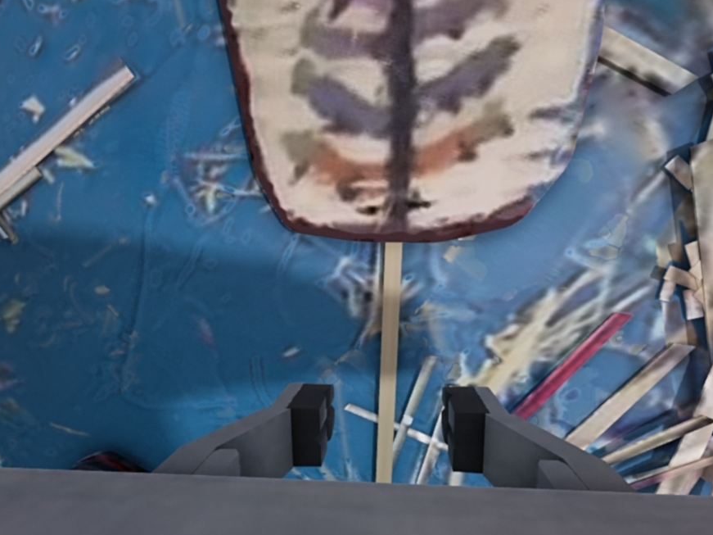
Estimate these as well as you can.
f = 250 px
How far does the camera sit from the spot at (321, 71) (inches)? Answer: The range from the camera to the spot at (321, 71) is 5.1 in.
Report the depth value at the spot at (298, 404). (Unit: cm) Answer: Relative to the camera, the spot at (298, 404) sits at a depth of 7.2 cm.
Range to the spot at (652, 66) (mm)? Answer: Relative to the camera, the spot at (652, 66) sits at a depth of 110 mm.
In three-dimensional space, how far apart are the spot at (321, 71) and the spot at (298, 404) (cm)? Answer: The distance separating the spot at (321, 71) and the spot at (298, 404) is roughly 14.1 cm.
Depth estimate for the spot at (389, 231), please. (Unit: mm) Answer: The spot at (389, 231) lies at roughly 125 mm from the camera.
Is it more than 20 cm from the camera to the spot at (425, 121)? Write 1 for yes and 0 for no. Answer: 0
